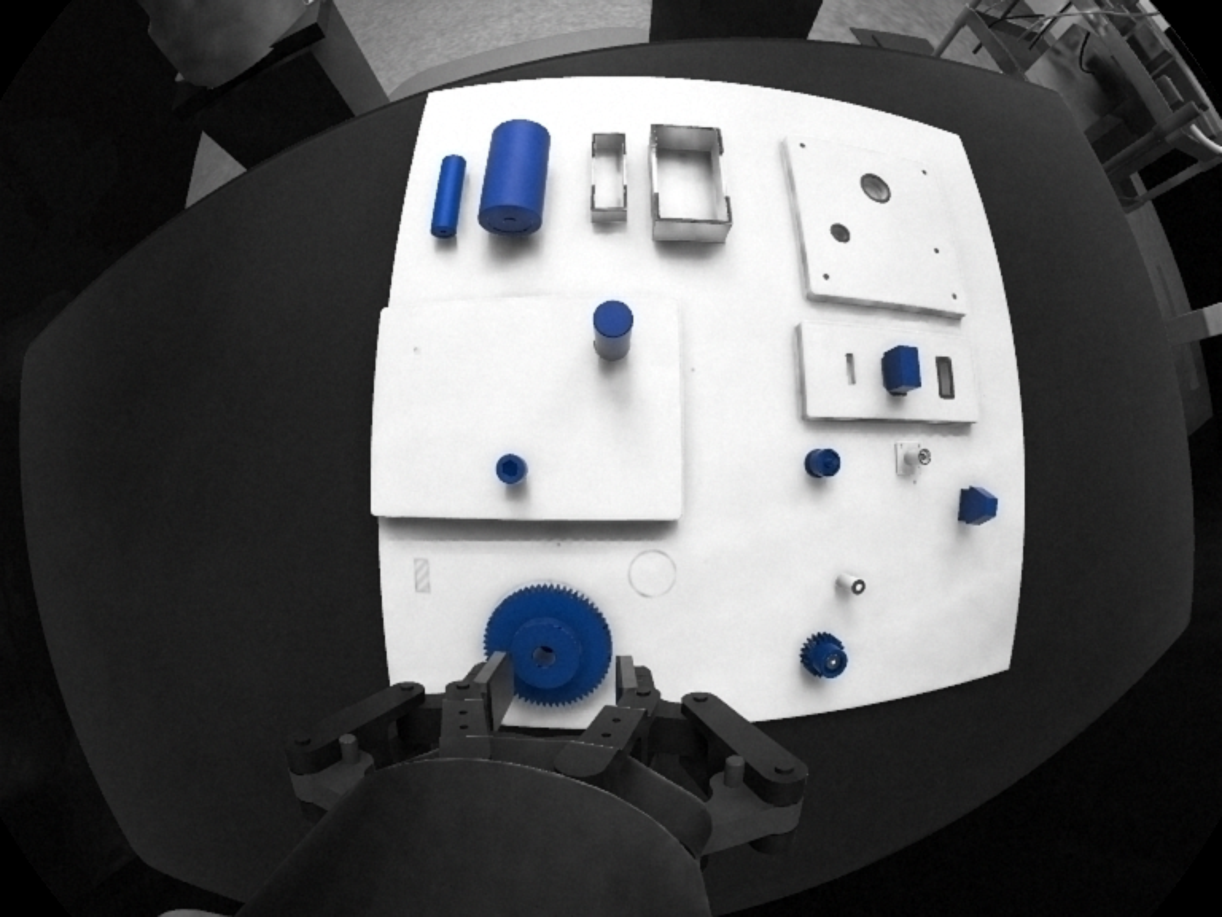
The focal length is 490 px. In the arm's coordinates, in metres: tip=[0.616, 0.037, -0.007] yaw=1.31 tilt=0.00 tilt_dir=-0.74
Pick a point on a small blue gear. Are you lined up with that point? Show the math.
Small blue gear: pixel (825, 642)
Going straight down, the gripper lands at: (567, 660)
Gap right in the image ~ 0.127 m
Gap up in the image ~ 0.000 m
Image right, in the arm's axes = (cos(yaw), sin(yaw)) = (cos(1.31), sin(1.31)) = (0.258, 0.966)
Image up, in the arm's axes = (-sin(yaw), cos(yaw)) = (-0.966, 0.258)
Move = gap right * image right + gap up * image up = 0.127 * (0.258, 0.966) + 0.000 * (-0.966, 0.258) = (0.033, 0.123) m
Goal = tip + move = (0.616, 0.037) + (0.033, 0.123) = (0.649, 0.160) m
Distance to move = sqrt(0.033**2 + 0.123**2) = 0.127 m
Lined up (within 0.02 m)? 0.127 >= 0.02, so no
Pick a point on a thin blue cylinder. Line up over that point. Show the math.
Thin blue cylinder: pixel (454, 190)
Going straight down, the gripper lands at: (567, 660)
Gap right in the image ~ -0.066 m
Gap up in the image ~ 0.238 m
Image right, in the arm's axes = (cos(yaw), sin(yaw)) = (cos(1.31), sin(1.31)) = (0.258, 0.966)
Image up, in the arm's axes = (-sin(yaw), cos(yaw)) = (-0.966, 0.258)
Move = gap right * image right + gap up * image up = -0.066 * (0.258, 0.966) + 0.238 * (-0.966, 0.258) = (-0.247, -0.002) m
Goal = tip + move = (0.616, 0.037) + (-0.247, -0.002) = (0.369, 0.035) m
Distance to move = sqrt((-0.247)**2 + (-0.002)**2) = 0.247 m
Already lined up (within 0.02 m)? 0.247 >= 0.02, so no
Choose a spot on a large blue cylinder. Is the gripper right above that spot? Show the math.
Large blue cylinder: pixel (522, 158)
Going straight down, the gripper lands at: (567, 660)
Gap right in the image ~ -0.025 m
Gap up in the image ~ 0.241 m
Image right, in the arm's axes = (cos(yaw), sin(yaw)) = (cos(1.31), sin(1.31)) = (0.258, 0.966)
Image up, in the arm's axes = (-sin(yaw), cos(yaw)) = (-0.966, 0.258)
Move = gap right * image right + gap up * image up = -0.025 * (0.258, 0.966) + 0.241 * (-0.966, 0.258) = (-0.239, 0.038) m
Goal = tip + move = (0.616, 0.037) + (-0.239, 0.038) = (0.377, 0.075) m
Distance to move = sqrt((-0.239)**2 + 0.038**2) = 0.242 m
Lined up (within 0.02 m)? 0.242 >= 0.02, so no
